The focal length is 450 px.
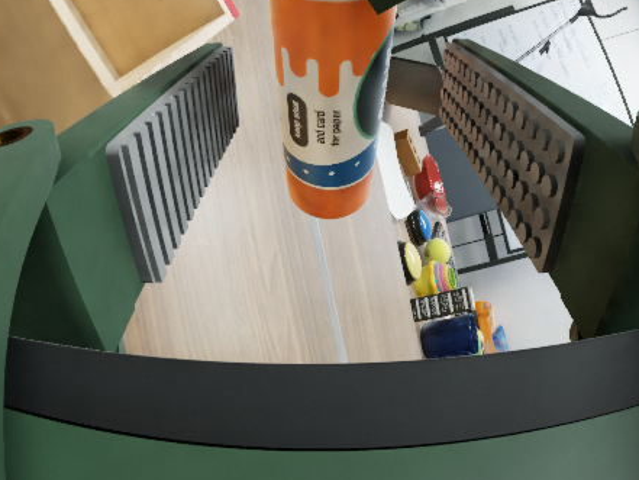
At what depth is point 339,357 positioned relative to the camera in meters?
0.432

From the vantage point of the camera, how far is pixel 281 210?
40.0cm

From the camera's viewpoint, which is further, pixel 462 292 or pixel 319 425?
pixel 462 292

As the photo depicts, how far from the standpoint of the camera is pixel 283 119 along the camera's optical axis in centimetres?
10.9

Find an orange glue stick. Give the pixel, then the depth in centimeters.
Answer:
(329, 109), 9.6 centimeters

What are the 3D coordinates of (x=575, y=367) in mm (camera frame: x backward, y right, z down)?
(-20, 13, 7)

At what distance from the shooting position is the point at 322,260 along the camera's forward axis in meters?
0.448

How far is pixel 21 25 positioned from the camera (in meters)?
0.119

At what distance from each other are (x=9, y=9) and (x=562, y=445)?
7.02 inches

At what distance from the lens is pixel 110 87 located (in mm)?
134

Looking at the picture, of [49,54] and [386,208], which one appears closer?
[49,54]

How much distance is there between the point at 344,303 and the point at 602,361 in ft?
1.487

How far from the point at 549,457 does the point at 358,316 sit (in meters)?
0.485

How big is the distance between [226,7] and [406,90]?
0.789 metres

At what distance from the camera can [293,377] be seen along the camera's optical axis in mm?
22

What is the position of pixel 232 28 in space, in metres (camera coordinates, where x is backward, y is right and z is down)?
(-0.388, -0.085, -0.200)

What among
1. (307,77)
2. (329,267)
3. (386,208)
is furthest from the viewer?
(386,208)

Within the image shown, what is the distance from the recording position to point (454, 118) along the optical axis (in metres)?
0.102
